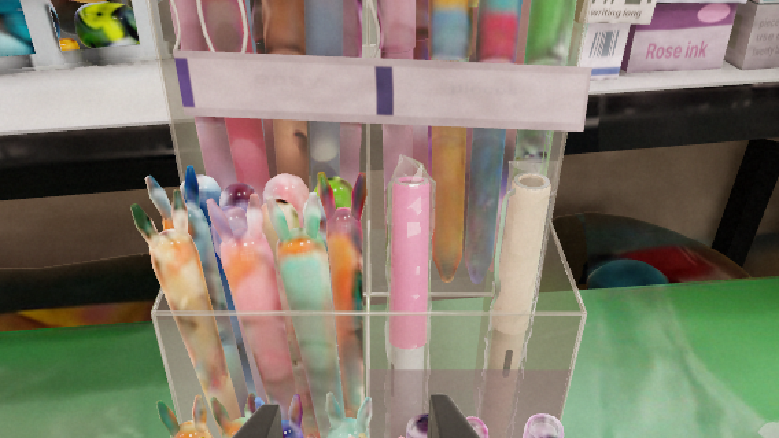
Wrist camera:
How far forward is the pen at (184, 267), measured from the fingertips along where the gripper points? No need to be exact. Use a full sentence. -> In the pointing direction, the distance still to close between the jaws and the pen at (184, 267) is 8 centimeters.
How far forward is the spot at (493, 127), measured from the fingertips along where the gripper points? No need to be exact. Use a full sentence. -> In the pointing direction, the distance still to close between the jaws and the spot at (493, 127) is 12 centimeters.
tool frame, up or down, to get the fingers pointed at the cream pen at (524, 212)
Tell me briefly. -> Go down.
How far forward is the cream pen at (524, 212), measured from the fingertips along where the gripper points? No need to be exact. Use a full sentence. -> In the pointing direction, the distance still to close between the jaws and the cream pen at (524, 212) is 10 centimeters.
